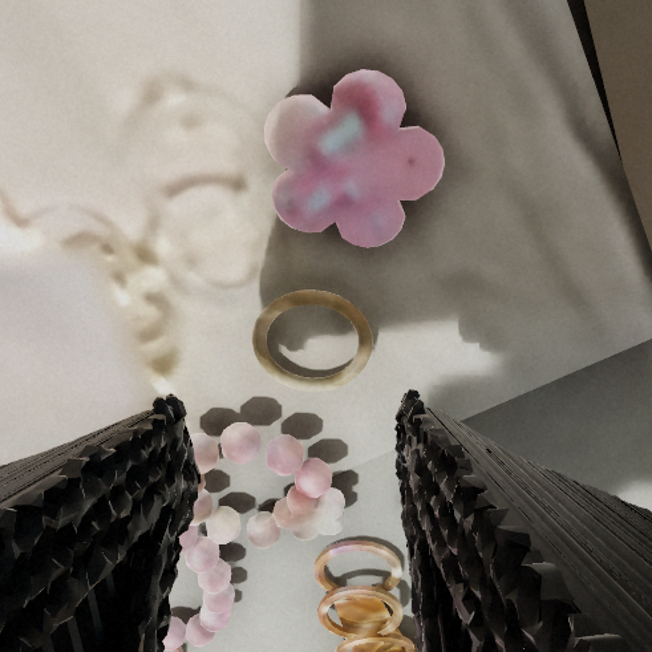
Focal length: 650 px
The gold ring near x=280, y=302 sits 118 millimeters from the camera.
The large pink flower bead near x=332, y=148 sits 98 millimeters from the camera.
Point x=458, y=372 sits 131 millimeters from the camera.
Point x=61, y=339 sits 128 millimeters from the camera.
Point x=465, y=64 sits 99 millimeters from the camera.
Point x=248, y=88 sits 101 millimeters from the camera.
